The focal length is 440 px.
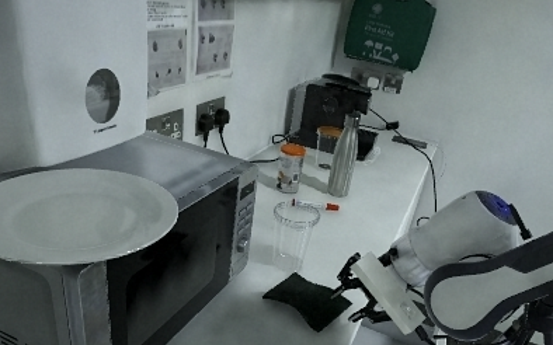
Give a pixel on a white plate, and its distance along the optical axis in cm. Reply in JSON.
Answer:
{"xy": [83, 226], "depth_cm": 54.3}

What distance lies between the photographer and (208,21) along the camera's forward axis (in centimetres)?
113.8

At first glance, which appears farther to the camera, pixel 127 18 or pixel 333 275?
pixel 333 275

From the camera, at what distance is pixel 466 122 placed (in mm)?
2026

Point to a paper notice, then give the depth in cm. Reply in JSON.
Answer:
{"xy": [223, 4], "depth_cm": 118.7}

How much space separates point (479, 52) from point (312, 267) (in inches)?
55.90

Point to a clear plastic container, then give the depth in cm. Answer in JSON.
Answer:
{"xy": [303, 218], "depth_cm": 99.2}

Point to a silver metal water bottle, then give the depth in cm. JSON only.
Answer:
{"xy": [348, 150], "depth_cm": 130.4}

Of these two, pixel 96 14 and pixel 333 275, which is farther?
pixel 333 275

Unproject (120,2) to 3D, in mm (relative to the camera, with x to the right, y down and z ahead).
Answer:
(-224, -240, 681)

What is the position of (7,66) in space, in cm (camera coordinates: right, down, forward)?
(-33.3, -12.7, 58.1)

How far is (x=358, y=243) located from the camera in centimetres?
111.8

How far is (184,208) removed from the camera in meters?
0.641

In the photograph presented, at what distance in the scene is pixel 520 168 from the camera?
1.982 meters

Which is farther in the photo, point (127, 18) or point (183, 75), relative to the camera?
point (183, 75)

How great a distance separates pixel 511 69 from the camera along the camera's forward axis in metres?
1.897

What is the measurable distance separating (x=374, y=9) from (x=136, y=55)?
146.2cm

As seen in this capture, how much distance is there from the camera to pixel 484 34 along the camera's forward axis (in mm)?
1905

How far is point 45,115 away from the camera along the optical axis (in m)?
0.611

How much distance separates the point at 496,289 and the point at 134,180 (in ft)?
1.660

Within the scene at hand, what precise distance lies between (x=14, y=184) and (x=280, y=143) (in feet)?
4.039
